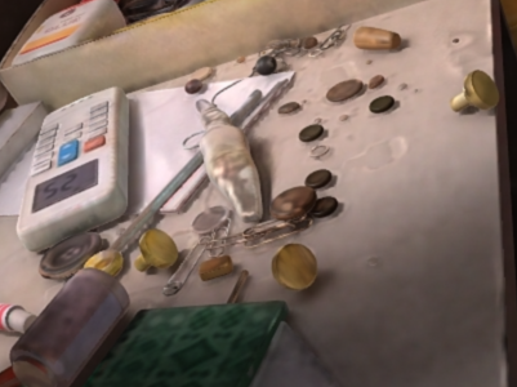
Give an estimate of the overall length of the lilac thread spool at (81, 316). Roughly is fine. Write numbers in words.
Five centimetres.
Does the lilac thread spool at (81, 316) measure wider than 4 centimetres across? Write 1 for yes and 0 for no.
0
I need to know which is nearer the camera, the white remote control or the green patterned pack at (201, 347).
The green patterned pack.
